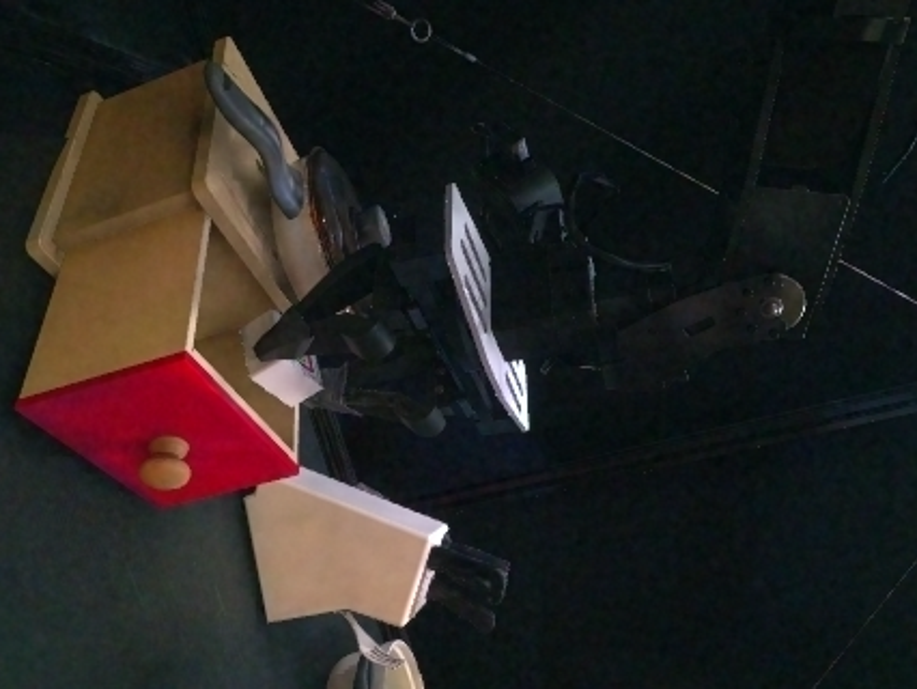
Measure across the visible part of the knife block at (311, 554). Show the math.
Physical size ≈ 12.8 cm
Edge pixels: (249, 529), (415, 596)
Size in pixels = √((415 − 249)² + (596 − 529)²) = 179 px
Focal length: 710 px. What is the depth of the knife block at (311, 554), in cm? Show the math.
Distance from the camera = focal length × physical size / size in pixels = 710 × 12.8 / 179 = 50.8 cm
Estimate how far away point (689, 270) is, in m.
0.332
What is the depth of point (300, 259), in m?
0.401
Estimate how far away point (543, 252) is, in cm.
33.7
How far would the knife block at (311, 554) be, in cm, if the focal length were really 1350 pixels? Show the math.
Distance from the camera = focal length × physical size / size in pixels = 1350 × 12.8 / 179 = 96.5 cm
